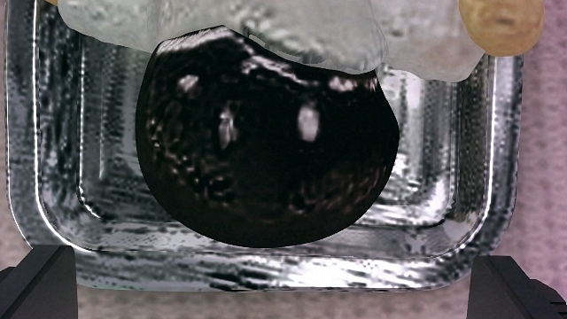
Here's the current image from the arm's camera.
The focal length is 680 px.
The approach depth from the fingertips to pixel x=381, y=19 is about 7.4 centimeters.
Measured in the wrist cam image, pixel x=381, y=19's vertical distance from the end effector's aim line is 5.3 centimeters up.
With respect to the gripper tips, the lateral displacement of pixel x=379, y=283 is 3.8 centimeters to the right.
